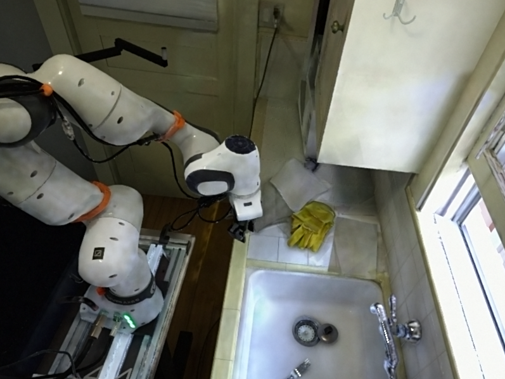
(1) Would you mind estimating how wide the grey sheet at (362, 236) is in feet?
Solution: about 0.5 feet
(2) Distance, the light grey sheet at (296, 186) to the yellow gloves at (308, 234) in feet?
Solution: about 0.9 feet
